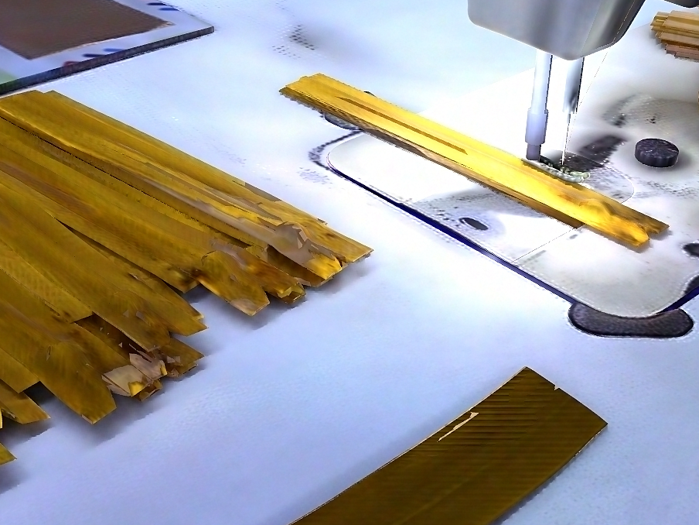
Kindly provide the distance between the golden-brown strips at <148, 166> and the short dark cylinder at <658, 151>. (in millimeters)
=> 236
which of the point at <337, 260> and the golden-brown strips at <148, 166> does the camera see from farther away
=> golden-brown strips at <148, 166>
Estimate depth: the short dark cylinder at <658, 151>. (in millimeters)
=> 500
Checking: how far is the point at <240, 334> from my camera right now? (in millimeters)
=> 390
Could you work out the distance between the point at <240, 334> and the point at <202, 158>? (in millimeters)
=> 140
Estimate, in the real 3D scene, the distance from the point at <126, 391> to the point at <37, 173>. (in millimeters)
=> 162
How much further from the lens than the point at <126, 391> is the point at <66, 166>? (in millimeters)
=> 134
